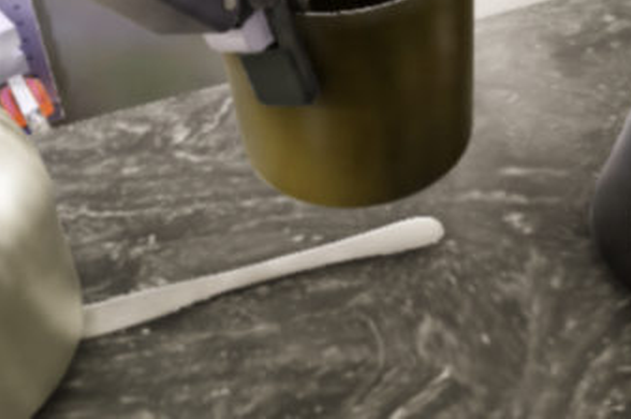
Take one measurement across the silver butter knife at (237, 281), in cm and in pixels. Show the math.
Physical size ≈ 18.5 cm
Edges: (82, 323), (441, 226)
Apparent size = √((441 − 82)² + (323 − 226)²) = 372 px
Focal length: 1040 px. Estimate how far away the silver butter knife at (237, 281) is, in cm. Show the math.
Distance = focal length × physical size ÷ apparent size = 1040 × 18.5 ÷ 372 = 51.7 cm
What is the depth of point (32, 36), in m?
0.844
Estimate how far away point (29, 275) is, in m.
0.427
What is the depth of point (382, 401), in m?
0.464
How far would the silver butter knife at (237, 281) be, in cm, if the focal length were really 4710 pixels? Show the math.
Distance = focal length × physical size ÷ apparent size = 4710 × 18.5 ÷ 372 = 234.2 cm
